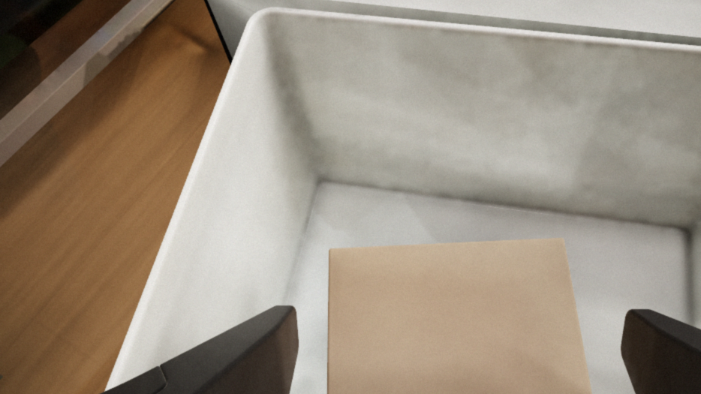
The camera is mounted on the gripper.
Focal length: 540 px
To aim at the brown cube, where should the TCP go, across and up or down?

Right: 0.2 cm and down: 0.7 cm.

To aim at pixel <410, 55>, where should the TCP go, across and up or down?

Left: 1.1 cm and up: 5.3 cm.

To aim at pixel <606, 211>, where should the TCP go, across and up or down?

Right: 5.9 cm and up: 0.1 cm.

how far forward must the claw go to be level with the brown cube

~1.2 cm.

